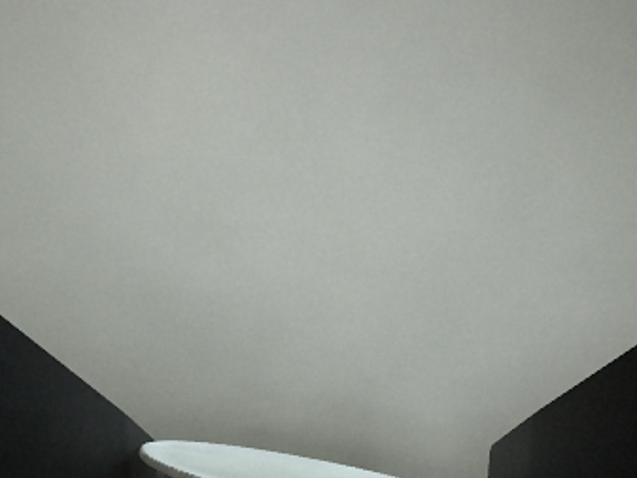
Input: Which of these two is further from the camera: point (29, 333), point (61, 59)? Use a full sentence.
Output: For point (29, 333) versus point (61, 59), the deeper object is point (61, 59).
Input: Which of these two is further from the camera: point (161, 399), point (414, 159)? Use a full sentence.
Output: For point (161, 399) versus point (414, 159), the deeper object is point (414, 159).
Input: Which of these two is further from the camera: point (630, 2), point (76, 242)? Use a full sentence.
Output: For point (630, 2) versus point (76, 242), the deeper object is point (630, 2).
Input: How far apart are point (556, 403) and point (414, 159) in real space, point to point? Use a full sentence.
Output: The segment joining point (556, 403) and point (414, 159) has a length of 9.3 centimeters.
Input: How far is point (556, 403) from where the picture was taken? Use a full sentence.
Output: Seen from the camera, point (556, 403) lies at a depth of 6.1 centimeters.
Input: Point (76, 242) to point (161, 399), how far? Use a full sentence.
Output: The straight-line distance between point (76, 242) and point (161, 399) is 4.1 centimeters.
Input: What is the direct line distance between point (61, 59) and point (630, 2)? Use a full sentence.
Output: The Euclidean distance from point (61, 59) to point (630, 2) measures 16.8 centimeters.
